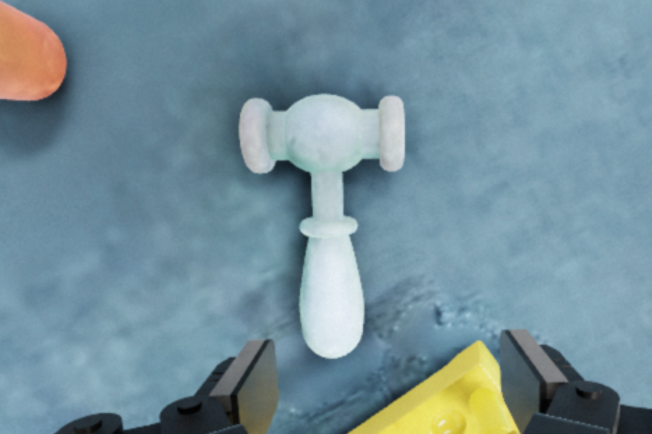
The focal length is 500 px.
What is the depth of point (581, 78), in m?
0.243
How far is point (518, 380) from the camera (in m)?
0.130
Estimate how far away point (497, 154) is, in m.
0.249
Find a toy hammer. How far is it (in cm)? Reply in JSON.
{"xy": [337, 141], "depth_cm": 21.6}
